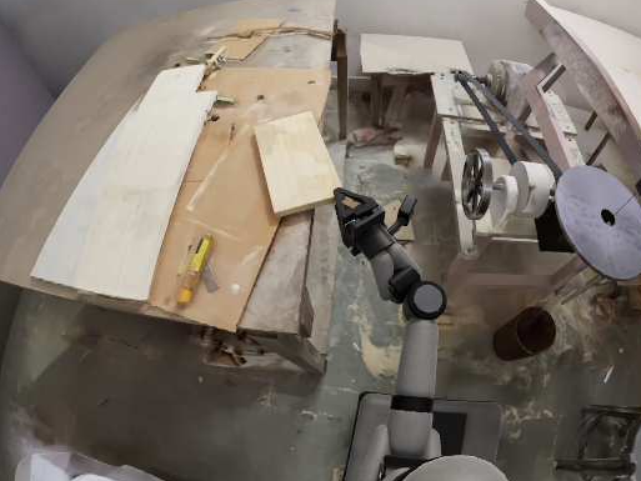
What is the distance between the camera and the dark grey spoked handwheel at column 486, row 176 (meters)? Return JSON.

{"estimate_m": 0.548}

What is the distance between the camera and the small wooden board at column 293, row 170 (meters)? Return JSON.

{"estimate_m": 0.641}

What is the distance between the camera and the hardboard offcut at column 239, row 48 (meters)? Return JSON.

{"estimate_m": 0.935}

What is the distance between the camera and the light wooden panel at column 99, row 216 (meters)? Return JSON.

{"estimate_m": 0.650}

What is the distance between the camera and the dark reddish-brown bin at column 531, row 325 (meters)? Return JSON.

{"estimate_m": 1.064}

